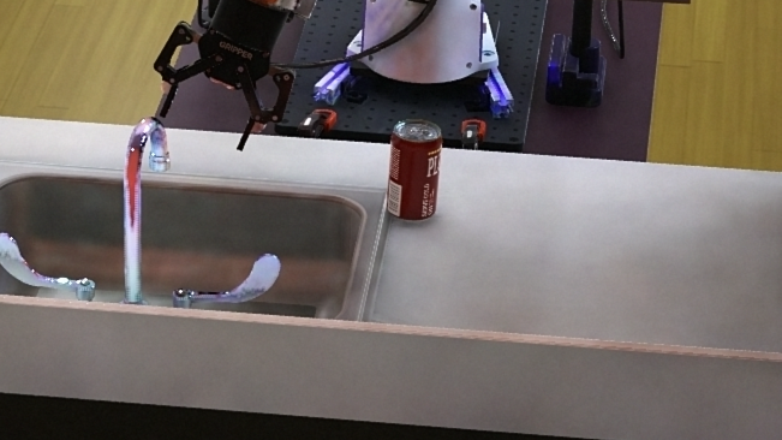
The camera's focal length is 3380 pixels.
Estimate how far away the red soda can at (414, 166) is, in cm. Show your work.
True span ≈ 11.6 cm
Opposite edges: (410, 222), (418, 119)
Apparent span = √((418 - 410)² + (222 - 119)²) = 103 px
Depth = focal length × true span / apparent span = 3380 × 11.6 / 103 = 380.7 cm
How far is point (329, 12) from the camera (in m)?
4.373
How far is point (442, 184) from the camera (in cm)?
387.5
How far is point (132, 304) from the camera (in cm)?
340.5
